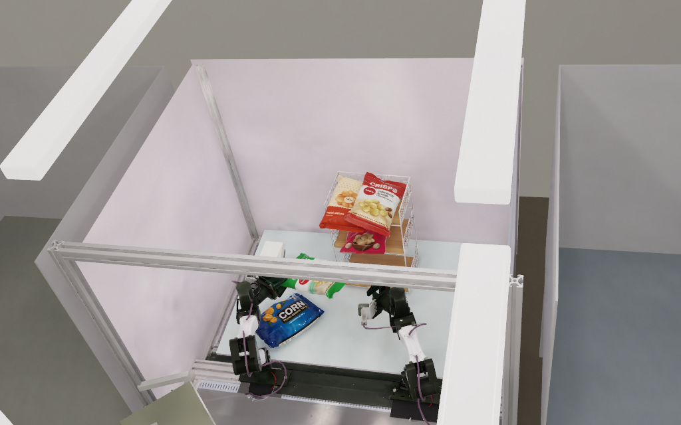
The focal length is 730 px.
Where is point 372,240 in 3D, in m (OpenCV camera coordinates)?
(0.125, 0.112, 2.913)

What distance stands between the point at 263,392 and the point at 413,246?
88.8cm

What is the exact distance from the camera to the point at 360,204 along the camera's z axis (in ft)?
9.117

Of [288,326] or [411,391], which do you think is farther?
[288,326]

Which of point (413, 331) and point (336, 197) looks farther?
point (336, 197)

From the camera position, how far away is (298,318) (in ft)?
9.901

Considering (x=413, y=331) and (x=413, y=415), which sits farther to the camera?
(x=413, y=415)

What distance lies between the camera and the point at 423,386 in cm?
238.1

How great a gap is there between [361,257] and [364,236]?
342 millimetres

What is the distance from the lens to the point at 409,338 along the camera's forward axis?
8.155 feet

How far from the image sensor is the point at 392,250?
293.9 cm

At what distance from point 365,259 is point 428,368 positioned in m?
0.936

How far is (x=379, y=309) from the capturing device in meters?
2.692

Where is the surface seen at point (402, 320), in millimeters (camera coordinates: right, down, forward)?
(217, 378, 2564)

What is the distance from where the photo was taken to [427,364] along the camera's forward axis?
7.778 feet

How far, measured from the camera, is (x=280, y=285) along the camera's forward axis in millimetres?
2884

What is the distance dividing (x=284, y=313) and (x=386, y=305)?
545 mm

